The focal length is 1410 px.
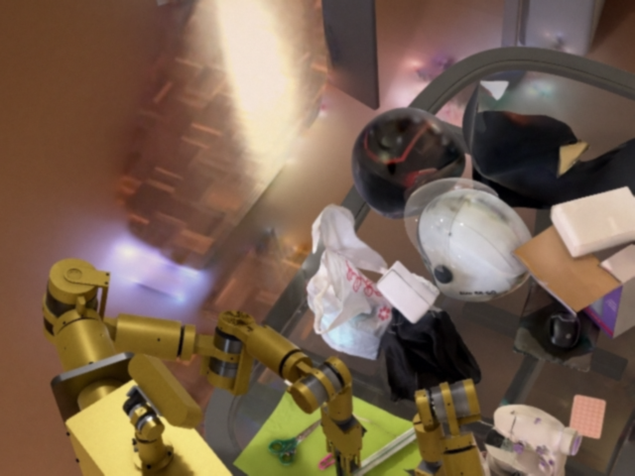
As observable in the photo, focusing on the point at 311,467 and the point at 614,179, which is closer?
the point at 311,467

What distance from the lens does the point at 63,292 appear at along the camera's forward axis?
2.667 meters

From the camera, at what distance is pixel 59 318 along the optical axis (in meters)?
2.690

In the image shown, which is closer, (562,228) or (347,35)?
(562,228)

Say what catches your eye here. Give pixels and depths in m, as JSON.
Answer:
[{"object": "white plastic bag", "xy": [368, 314], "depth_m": 3.183}, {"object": "white ruler", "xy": [405, 439], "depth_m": 3.021}, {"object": "white helmet", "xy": [459, 243], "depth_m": 3.151}]

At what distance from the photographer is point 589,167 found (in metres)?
3.399

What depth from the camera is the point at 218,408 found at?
10.298ft

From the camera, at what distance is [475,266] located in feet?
10.345

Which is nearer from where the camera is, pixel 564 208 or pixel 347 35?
pixel 564 208

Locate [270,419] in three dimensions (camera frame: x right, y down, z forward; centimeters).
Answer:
(-10.4, 40.0, 310.8)

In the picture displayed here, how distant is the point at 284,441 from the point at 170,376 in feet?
2.590

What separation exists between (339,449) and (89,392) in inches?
21.53

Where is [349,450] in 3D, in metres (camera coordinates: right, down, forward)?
(0.064, 0.423, 2.808)

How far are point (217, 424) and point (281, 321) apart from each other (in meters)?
0.307

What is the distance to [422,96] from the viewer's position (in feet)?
12.217

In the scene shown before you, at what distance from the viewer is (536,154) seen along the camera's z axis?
332.6cm

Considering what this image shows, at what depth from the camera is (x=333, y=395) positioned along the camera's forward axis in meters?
2.633

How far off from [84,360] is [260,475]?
59.1cm
